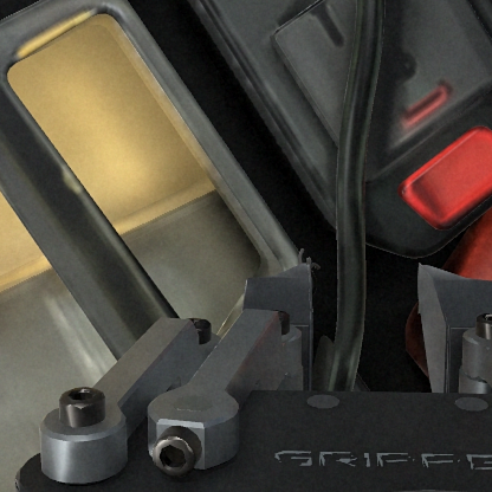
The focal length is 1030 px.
- Approach-axis distance from fingertips to the black flexible tube, please.
- 0.043 metres
- Approach-axis distance from fingertips to the point at x=455, y=70, please.
- 0.057 metres
- Approach-axis distance from fingertips to the point at x=230, y=227, please.
- 0.084 metres
- Is the point at x=230, y=227 right of the gripper or left of it?
- left
- Gripper-frame vertical error to the black flexible tube?
- down 0.028 metres
